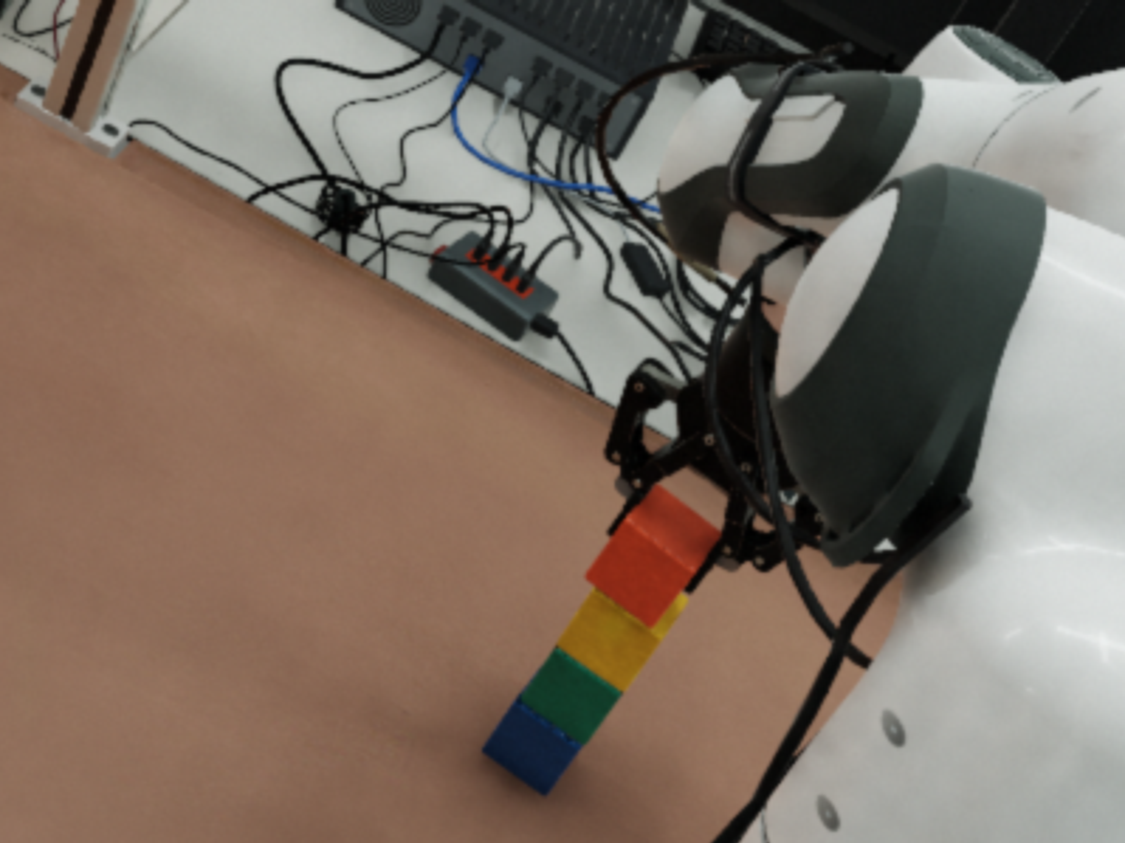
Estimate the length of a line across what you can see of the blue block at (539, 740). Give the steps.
Real span ≈ 5.1 cm
Edges: (504, 715), (572, 763)
Span in the image = √((572 − 504)² + (763 − 715)²) = 83 px
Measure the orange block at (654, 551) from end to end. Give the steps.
Real span ≈ 6.9 cm
Edges: (617, 602), (688, 507)
Span in the image = √((688 − 617)² + (602 − 507)²) = 119 px
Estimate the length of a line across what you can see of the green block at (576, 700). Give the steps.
Real span ≈ 4.8 cm
Edges: (538, 673), (603, 719)
Span in the image = √((603 − 538)² + (719 − 673)²) = 80 px
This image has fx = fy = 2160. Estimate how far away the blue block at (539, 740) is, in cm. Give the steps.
Distance from the camera = focal length × real span / span in the image = 2160 × 5.1 / 83 = 132.7 cm
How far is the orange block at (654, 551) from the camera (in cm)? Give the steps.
Distance from the camera = focal length × real span / span in the image = 2160 × 6.9 / 119 = 125.2 cm
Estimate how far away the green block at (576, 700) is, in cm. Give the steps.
Distance from the camera = focal length × real span / span in the image = 2160 × 4.8 / 80 = 129.6 cm
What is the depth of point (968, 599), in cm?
56.9
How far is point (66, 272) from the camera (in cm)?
149.7
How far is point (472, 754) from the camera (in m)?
1.348
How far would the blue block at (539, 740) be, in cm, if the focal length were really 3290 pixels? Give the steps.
Distance from the camera = focal length × real span / span in the image = 3290 × 5.1 / 83 = 202.2 cm
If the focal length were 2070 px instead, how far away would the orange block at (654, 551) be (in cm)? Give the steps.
Distance from the camera = focal length × real span / span in the image = 2070 × 6.9 / 119 = 120.0 cm
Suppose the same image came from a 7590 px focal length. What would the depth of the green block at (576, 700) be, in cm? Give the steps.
Distance from the camera = focal length × real span / span in the image = 7590 × 4.8 / 80 = 455.4 cm
